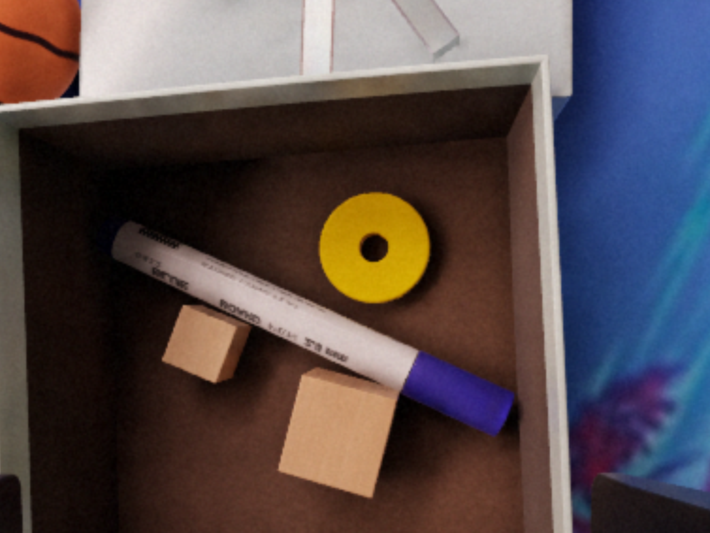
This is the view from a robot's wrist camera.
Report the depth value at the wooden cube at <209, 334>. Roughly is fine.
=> Estimated at 23 cm.
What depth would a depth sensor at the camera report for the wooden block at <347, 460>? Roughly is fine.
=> Close to 21 cm.
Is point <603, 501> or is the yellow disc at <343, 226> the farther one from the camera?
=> The yellow disc at <343, 226>.
